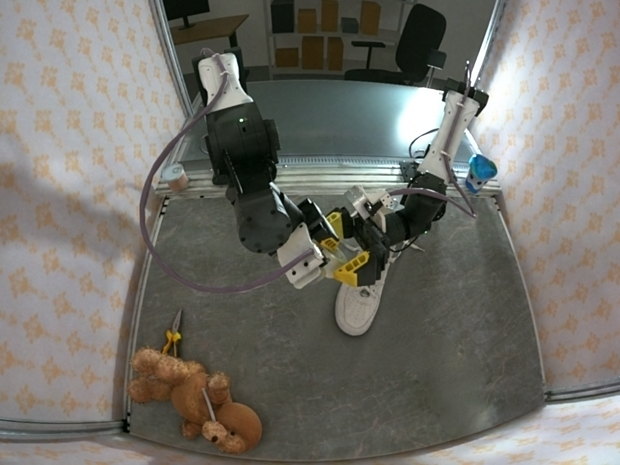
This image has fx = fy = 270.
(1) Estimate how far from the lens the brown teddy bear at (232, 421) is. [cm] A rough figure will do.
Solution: Approx. 42 cm.
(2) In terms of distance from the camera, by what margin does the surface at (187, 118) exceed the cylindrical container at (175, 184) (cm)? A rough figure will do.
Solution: Approx. 25 cm.
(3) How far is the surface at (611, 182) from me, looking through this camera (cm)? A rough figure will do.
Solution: Approx. 35 cm.
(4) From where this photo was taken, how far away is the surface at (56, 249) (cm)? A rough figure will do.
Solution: Approx. 38 cm.
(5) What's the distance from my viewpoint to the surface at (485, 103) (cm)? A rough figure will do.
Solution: Approx. 40 cm.
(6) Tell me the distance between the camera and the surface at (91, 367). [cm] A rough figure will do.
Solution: Approx. 44 cm.
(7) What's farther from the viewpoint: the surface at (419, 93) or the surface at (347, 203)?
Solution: The surface at (419, 93).
